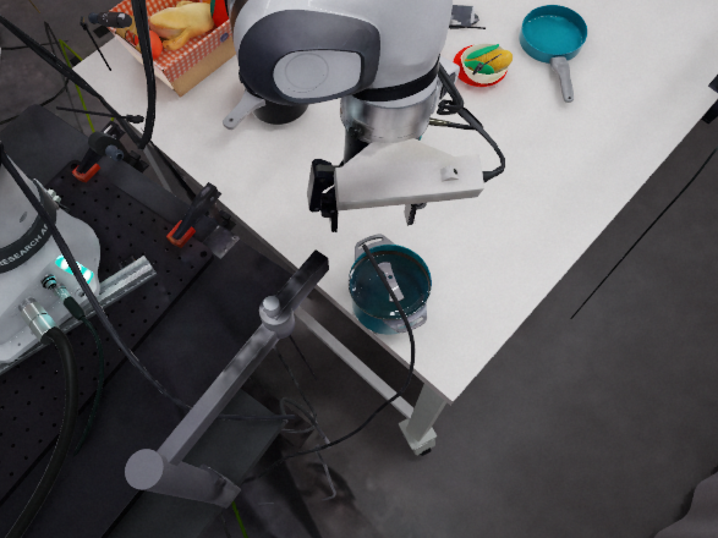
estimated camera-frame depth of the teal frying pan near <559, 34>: 1.09 meters
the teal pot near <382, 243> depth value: 0.84 meters
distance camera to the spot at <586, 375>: 1.61 meters
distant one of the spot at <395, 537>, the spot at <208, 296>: the spot at <395, 537>
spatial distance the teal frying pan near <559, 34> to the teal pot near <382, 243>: 0.57 meters
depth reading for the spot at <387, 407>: 1.58 meters
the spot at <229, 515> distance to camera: 1.47 meters
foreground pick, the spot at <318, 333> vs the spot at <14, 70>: the spot at <318, 333>
